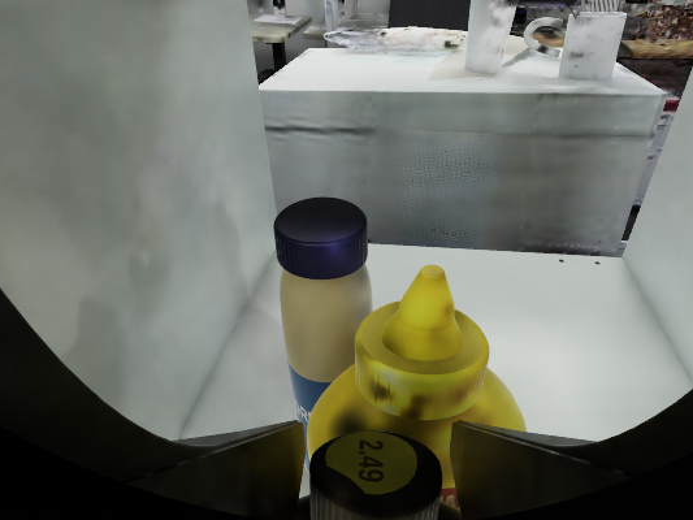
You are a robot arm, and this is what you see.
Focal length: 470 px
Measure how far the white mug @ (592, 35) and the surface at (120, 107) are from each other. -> 0.566 m
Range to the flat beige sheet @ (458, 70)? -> 0.648 m
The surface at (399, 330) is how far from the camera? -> 0.131 m
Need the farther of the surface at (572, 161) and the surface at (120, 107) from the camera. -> The surface at (572, 161)
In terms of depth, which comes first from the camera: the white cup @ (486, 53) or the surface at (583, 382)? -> The surface at (583, 382)
